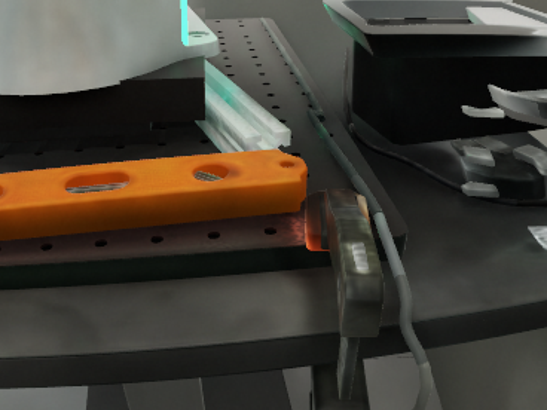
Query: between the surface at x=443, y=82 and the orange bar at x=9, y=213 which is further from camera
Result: the surface at x=443, y=82
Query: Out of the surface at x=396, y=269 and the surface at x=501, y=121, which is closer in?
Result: the surface at x=396, y=269
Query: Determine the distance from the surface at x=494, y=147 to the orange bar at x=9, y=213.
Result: approx. 260 mm
